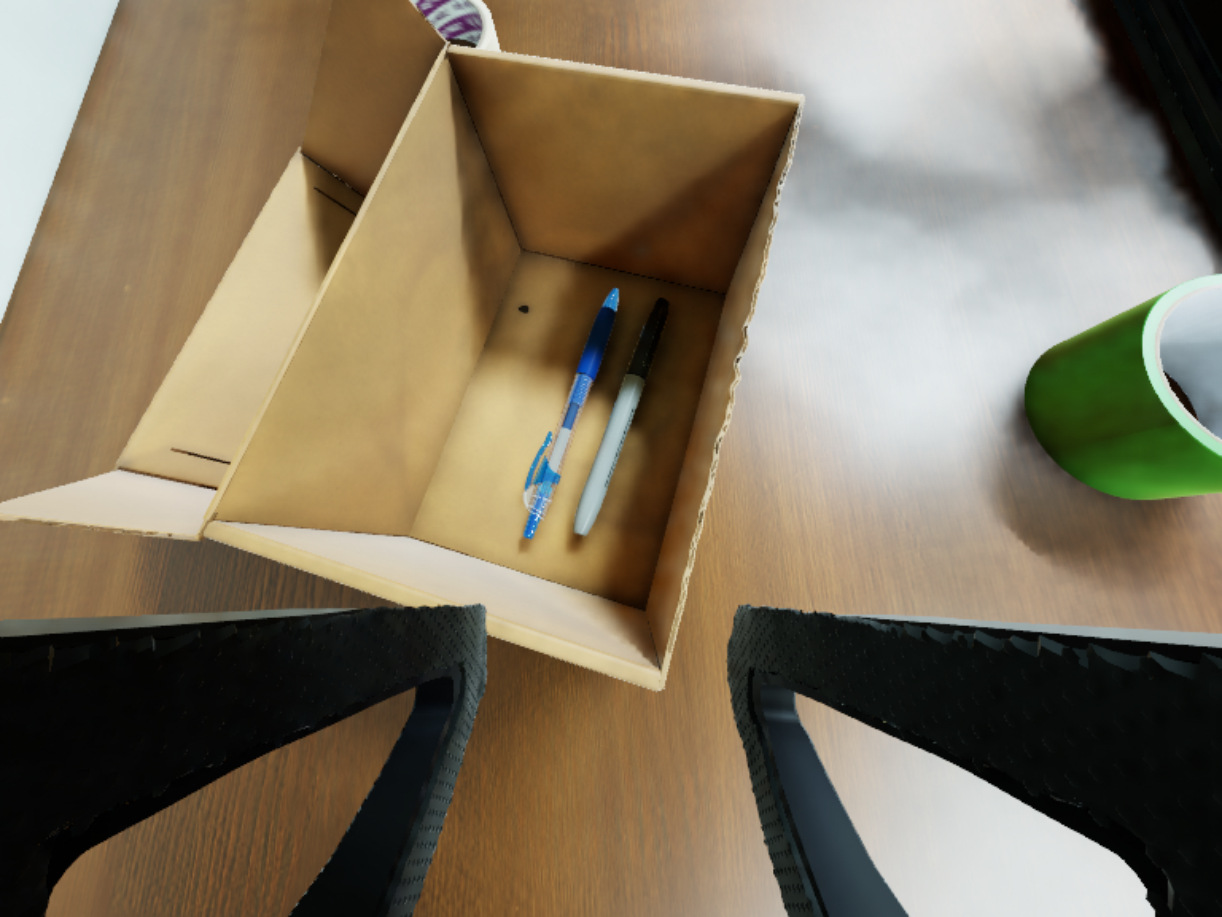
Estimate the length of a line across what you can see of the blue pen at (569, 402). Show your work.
Real span ≈ 13.9 cm
Edges: (523, 535), (608, 294)
Span in pixels = sqrt((608 - 523)^2 + (535 - 294)^2) = 256 px
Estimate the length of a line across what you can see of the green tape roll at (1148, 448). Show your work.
Real span ≈ 8.7 cm
Edges: (1123, 312), (1123, 498)
Span in pixels = 498 - 312 = 186 px
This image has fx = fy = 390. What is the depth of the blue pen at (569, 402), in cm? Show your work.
Distance from the camera = focal length * real span / span in pixels = 390 * 13.9 / 256 = 21.2 cm
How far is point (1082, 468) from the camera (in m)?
0.191
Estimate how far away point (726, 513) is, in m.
0.202
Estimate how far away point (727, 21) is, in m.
0.282
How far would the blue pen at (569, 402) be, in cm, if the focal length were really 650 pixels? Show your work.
Distance from the camera = focal length * real span / span in pixels = 650 * 13.9 / 256 = 35.3 cm
